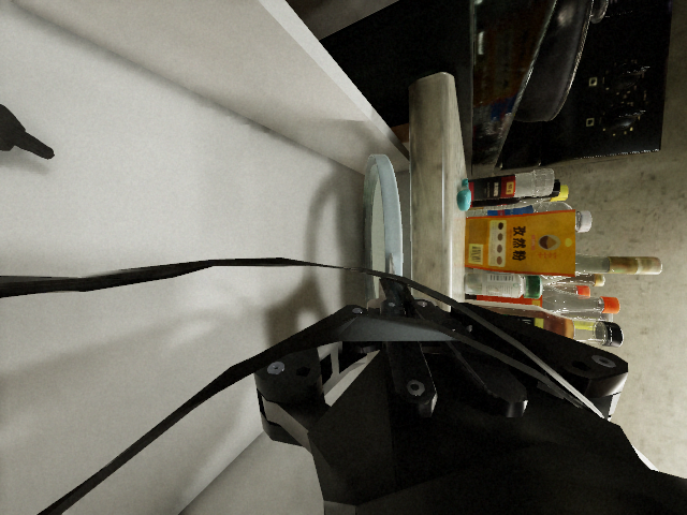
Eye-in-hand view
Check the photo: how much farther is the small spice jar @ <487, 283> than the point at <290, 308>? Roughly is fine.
8 inches.

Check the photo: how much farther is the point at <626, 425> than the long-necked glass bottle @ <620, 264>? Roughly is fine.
8 inches.

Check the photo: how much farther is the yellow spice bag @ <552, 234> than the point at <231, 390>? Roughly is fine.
10 inches.

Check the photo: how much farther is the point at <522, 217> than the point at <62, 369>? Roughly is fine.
14 inches.

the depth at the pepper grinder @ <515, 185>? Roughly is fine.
18 inches.

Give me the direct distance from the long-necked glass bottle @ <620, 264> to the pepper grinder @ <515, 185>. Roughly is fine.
8 inches.

